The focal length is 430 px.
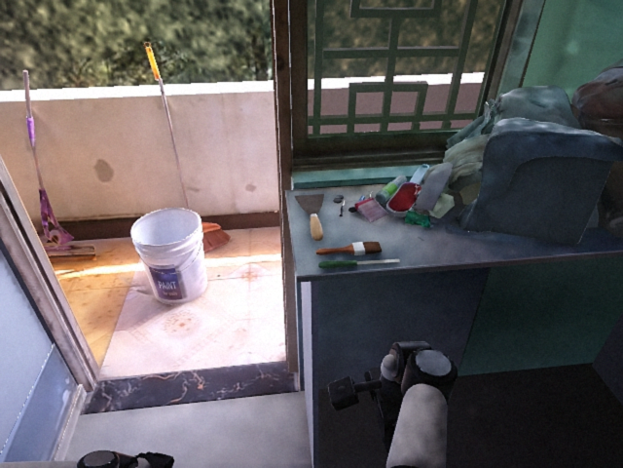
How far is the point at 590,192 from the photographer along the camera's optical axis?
84.8 cm

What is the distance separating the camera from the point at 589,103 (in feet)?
3.267

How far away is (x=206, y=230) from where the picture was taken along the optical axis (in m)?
2.349

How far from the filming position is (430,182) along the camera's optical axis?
1.017 metres

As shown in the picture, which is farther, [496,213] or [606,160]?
[496,213]

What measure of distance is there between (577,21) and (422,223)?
2.124ft

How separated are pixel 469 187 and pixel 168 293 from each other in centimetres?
148.2

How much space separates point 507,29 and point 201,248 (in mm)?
1483

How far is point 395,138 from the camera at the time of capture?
121.5 centimetres

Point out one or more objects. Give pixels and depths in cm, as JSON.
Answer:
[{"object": "green packet", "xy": [410, 216], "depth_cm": 99.0}, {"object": "white bucket", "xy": [159, 252], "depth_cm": 183.4}, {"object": "pink sachet", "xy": [373, 214], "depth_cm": 101.8}, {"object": "broom handle", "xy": [155, 67], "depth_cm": 201.7}, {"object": "grey-blue slab", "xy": [521, 158], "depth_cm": 83.6}]

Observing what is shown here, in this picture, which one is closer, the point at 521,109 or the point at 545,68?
the point at 521,109

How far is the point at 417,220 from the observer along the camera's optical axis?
3.214 ft

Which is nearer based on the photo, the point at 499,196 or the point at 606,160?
the point at 606,160

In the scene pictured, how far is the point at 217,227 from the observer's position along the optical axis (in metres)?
2.383

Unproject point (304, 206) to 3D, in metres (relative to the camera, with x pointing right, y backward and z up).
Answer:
(-0.018, -1.042, 0.068)

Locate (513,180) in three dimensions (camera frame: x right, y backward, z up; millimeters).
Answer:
(416, -878, 109)

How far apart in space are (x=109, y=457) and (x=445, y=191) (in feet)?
2.944

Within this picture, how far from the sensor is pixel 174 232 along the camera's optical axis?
2.120 metres
